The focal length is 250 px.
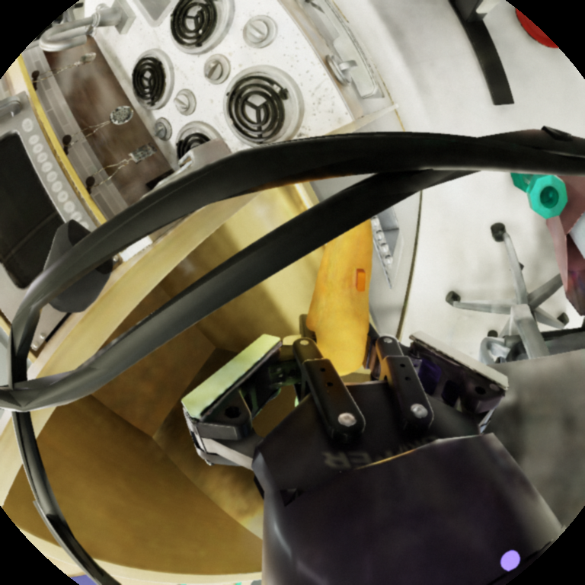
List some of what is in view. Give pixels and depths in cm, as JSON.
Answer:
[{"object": "office chair", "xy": [525, 344], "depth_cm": 40.9}]

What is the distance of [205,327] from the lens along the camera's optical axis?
1.535ft

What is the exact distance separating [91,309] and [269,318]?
0.830 feet

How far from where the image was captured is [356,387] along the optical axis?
93mm

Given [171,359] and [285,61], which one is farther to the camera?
[171,359]

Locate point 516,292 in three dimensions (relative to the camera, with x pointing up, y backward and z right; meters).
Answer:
(0.001, -0.670, 0.843)

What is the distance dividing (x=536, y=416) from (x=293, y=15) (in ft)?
1.700

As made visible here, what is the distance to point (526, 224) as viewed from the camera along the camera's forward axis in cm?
59.8

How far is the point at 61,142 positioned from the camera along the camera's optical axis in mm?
244

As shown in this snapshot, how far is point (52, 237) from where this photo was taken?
0.190 m

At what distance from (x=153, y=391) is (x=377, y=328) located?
0.419 m

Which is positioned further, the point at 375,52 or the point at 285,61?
the point at 375,52

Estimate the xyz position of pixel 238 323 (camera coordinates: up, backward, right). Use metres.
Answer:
(-0.047, -0.373, -0.083)

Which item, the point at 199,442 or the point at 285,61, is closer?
the point at 199,442

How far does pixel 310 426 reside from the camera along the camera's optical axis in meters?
0.074

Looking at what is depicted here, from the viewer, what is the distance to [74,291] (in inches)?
1.55

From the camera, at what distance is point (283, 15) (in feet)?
0.567

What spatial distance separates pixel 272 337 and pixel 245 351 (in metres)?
0.018
